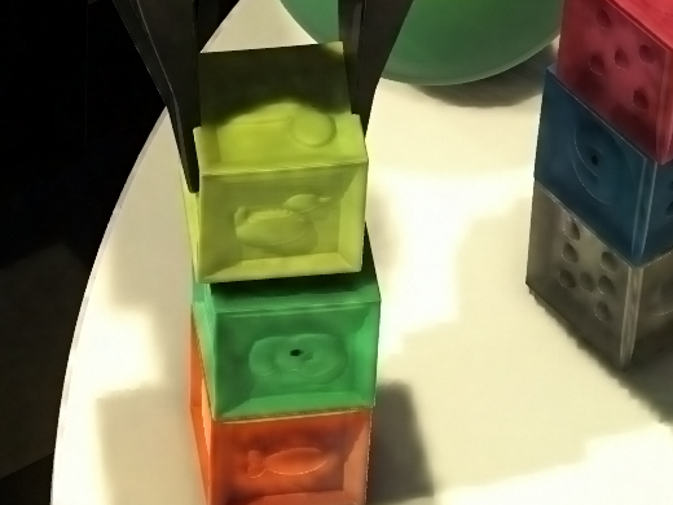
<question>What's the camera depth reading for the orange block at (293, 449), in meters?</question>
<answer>1.63 metres</answer>
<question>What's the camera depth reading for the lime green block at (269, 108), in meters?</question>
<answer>1.56 metres</answer>
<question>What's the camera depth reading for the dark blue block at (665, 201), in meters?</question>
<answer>1.66 metres</answer>
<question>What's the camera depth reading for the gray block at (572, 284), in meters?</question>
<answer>1.71 metres</answer>
